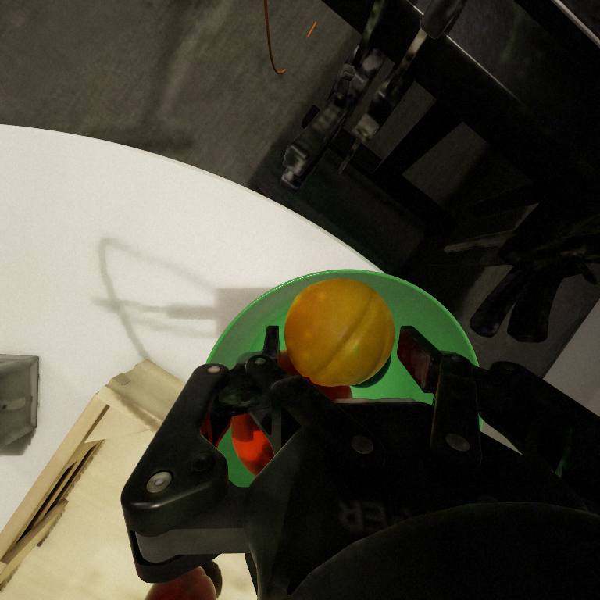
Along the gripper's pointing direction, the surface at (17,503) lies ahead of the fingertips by 0.5 centimeters.
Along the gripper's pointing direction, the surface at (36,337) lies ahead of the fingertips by 4.0 centimeters.
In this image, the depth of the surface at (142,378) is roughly 18.7 centimeters.
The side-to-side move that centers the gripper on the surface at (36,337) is 21.9 centimeters to the left.
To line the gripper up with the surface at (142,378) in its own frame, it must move 3.6 centimeters down.
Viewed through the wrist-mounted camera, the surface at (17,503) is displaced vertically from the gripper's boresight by 14.3 centimeters down.
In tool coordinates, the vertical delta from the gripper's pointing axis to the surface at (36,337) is 1.7 centimeters down.
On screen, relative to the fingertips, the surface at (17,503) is lower.
